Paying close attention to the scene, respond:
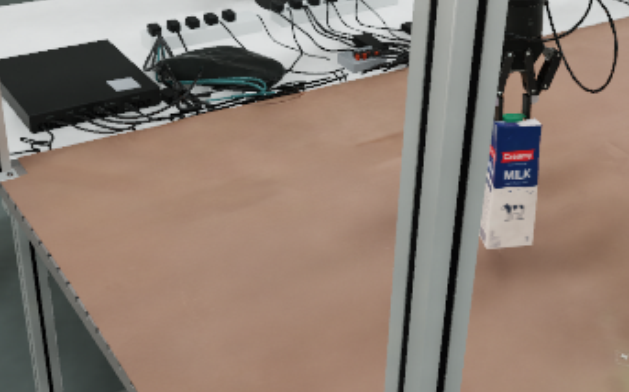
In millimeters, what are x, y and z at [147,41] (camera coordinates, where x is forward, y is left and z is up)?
(2181, 360, 336)

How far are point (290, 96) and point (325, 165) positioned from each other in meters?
0.285

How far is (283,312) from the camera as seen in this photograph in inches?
56.13

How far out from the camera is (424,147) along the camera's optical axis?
0.606 metres

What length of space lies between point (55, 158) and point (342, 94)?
1.898ft

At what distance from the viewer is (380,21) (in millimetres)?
2385

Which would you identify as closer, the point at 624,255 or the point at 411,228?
the point at 411,228

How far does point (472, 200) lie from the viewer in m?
0.625

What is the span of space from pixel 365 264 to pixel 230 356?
0.924 feet

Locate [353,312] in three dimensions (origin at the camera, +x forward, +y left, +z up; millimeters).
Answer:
(1427, -55, -165)

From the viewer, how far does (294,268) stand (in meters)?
1.515

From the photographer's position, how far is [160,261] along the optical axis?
1.526 metres

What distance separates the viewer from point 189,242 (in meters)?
1.568

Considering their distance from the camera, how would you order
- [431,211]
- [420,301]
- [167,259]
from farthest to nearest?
[167,259] > [420,301] > [431,211]

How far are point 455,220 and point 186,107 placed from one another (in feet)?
4.585

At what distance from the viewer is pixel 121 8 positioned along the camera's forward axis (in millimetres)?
2402

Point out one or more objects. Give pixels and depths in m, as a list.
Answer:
- computer [70, 92]: 1.925 m
